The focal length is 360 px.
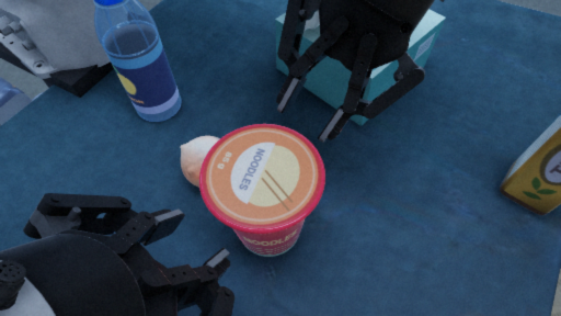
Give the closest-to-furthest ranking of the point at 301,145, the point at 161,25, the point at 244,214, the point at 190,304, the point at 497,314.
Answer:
the point at 190,304, the point at 244,214, the point at 301,145, the point at 497,314, the point at 161,25

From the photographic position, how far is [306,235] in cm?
42.0

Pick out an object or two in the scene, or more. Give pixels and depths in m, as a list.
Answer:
- clear bottle (138, 69): 0.429 m
- red instant noodle cup (258, 158): 0.325 m

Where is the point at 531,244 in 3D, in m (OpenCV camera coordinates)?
(0.284, 0.097, 0.411)

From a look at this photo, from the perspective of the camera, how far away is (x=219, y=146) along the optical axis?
1.094 ft

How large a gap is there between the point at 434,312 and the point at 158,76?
41.2 centimetres

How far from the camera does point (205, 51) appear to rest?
594 millimetres

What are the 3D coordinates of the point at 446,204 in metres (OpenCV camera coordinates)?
(0.200, 0.056, 0.439)

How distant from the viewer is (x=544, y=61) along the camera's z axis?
570 millimetres

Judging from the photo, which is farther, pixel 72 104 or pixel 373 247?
pixel 72 104

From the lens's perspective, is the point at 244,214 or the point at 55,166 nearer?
the point at 244,214

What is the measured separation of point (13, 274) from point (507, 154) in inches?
20.88

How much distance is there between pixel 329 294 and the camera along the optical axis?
0.384 metres

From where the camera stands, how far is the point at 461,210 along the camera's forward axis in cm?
43.4

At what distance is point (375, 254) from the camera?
1.334ft

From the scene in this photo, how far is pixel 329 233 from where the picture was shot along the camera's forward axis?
42.1cm

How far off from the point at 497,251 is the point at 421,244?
0.276 feet

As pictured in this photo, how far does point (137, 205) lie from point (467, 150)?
42.8 cm
